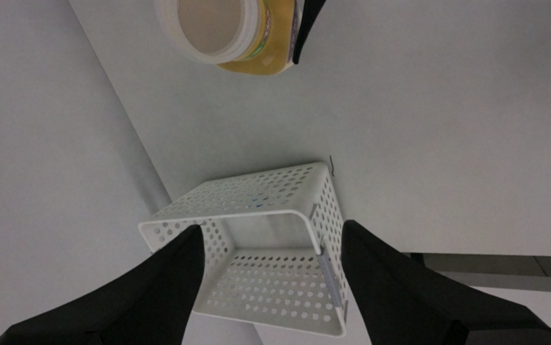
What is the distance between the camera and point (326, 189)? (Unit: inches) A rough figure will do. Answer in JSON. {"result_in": 13}
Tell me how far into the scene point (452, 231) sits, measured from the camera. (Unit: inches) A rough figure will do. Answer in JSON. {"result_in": 13}
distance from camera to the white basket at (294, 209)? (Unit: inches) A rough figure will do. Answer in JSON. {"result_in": 9}
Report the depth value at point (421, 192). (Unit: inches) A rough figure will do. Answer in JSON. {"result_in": 12}
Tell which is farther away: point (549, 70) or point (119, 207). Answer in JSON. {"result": "point (119, 207)"}
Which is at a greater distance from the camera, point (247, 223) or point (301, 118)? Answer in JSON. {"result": "point (247, 223)"}
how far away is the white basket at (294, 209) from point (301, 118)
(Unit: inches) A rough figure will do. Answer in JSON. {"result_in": 6}
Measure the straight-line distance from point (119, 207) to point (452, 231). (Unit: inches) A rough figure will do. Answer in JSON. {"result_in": 20}
